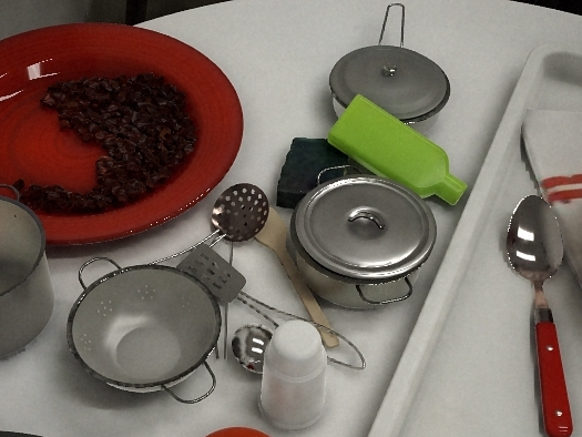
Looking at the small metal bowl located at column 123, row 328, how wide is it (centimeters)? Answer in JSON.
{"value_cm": 9.8}
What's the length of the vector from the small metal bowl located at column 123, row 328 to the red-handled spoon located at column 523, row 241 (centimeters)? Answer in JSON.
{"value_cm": 29.6}
